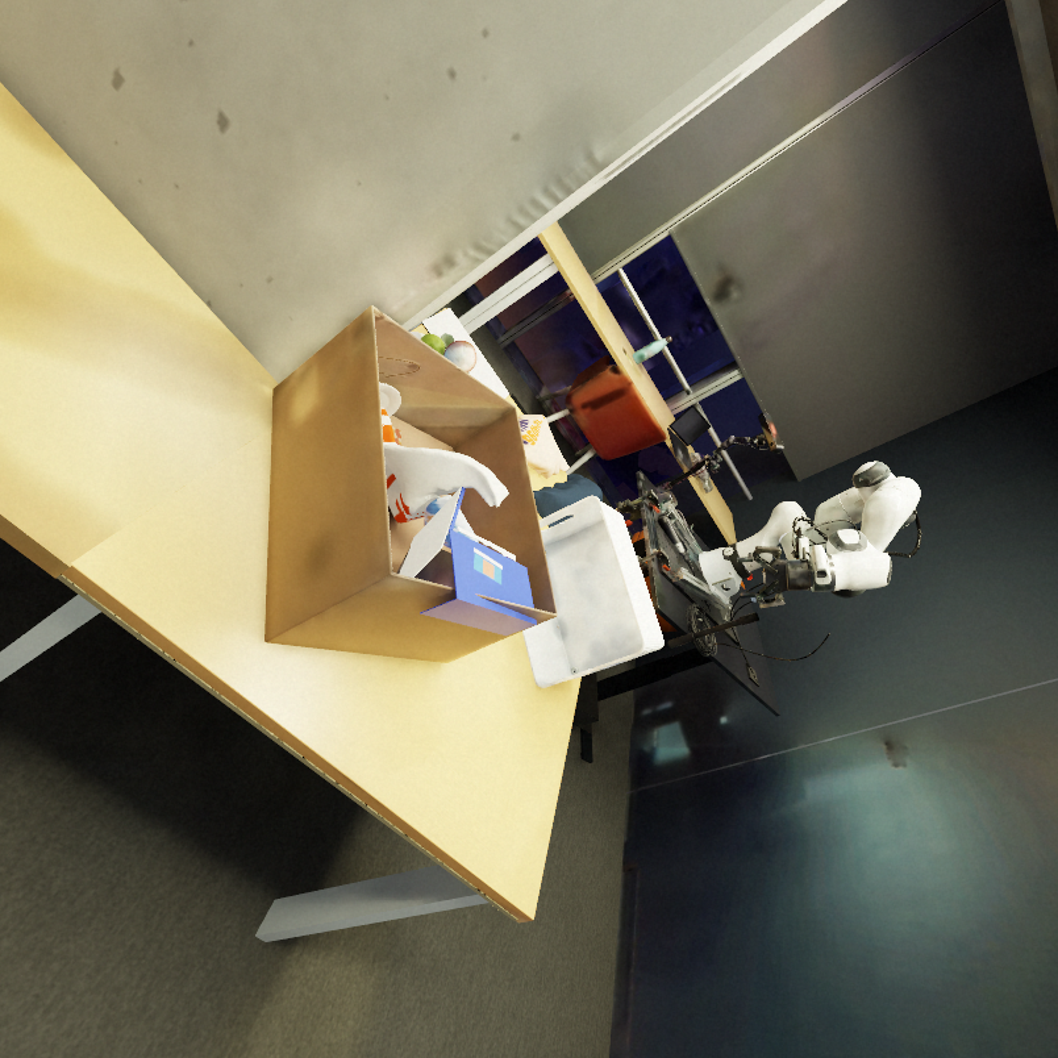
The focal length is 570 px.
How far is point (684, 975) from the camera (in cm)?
210.9
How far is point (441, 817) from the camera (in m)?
0.954
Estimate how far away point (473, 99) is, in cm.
76.3
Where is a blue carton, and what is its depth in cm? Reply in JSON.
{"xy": [486, 569], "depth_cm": 88.6}
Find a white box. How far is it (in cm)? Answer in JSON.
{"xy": [604, 615], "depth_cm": 143.7}
